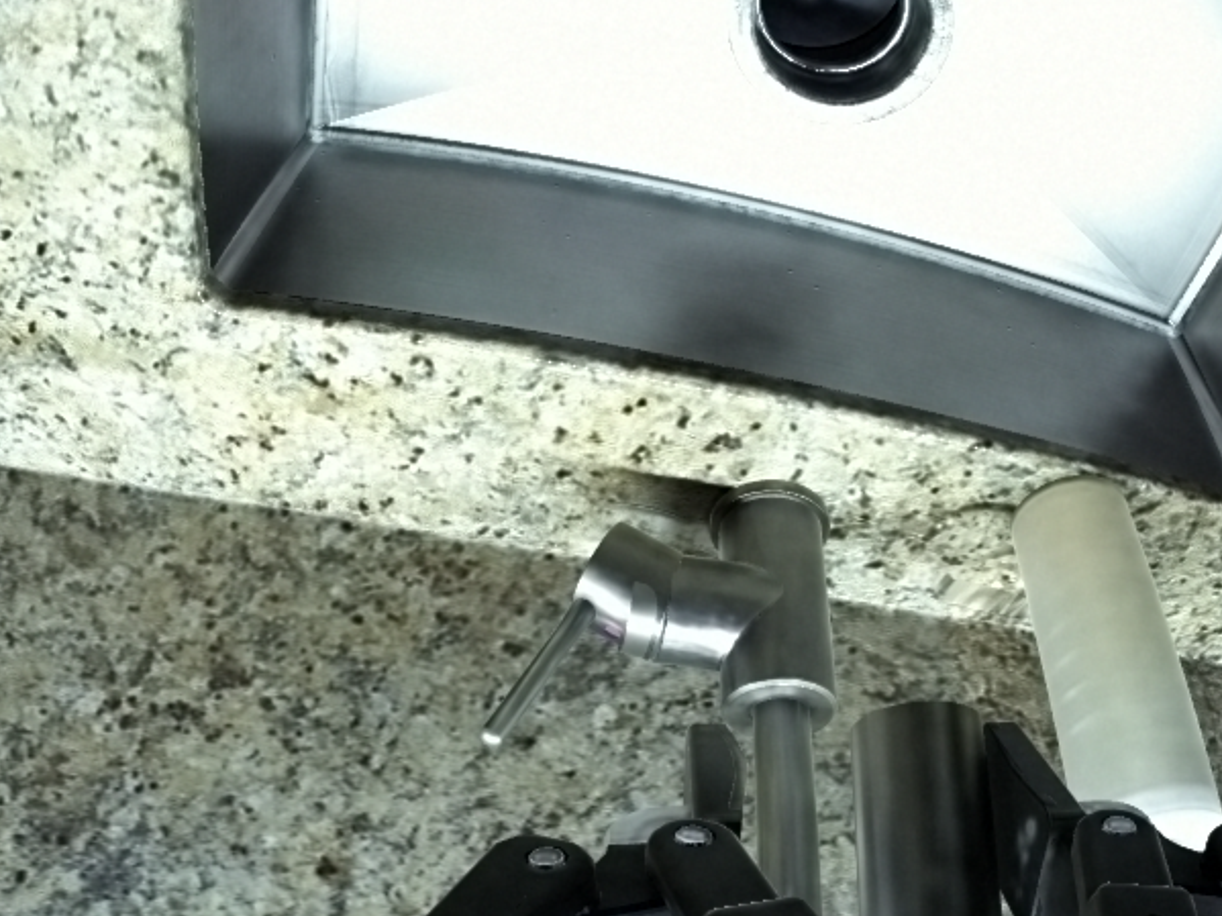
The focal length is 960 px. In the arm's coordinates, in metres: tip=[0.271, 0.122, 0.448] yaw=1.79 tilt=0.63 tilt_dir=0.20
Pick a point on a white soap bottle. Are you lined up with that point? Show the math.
White soap bottle: at (1070, 535)
Where the gripper would land if it went straight down: (752, 20)
Error right in the picture ≈ 0.143 m
Error up in the picture ≈ -0.151 m
Picture right, in the arm's axes = (cos(yaw), sin(yaw)) = (cos(1.79), sin(1.79)) = (-0.217, 0.976)
Picture up, in the arm's axes = (-sin(yaw), cos(yaw)) = (-0.976, -0.217)
Move = error right · picture right + error up · picture up = 0.143 · (-0.217, 0.976) + (-0.151) · (-0.976, -0.217) = (0.116, 0.172) m
Goal = tip + move = (0.271, 0.122) + (0.116, 0.172) = (0.387, 0.294) m
Distance to move = √(0.116² + 0.172²) = 0.207 m
Lined up (within 0.02 m)? 0.207 ≥ 0.02, so no
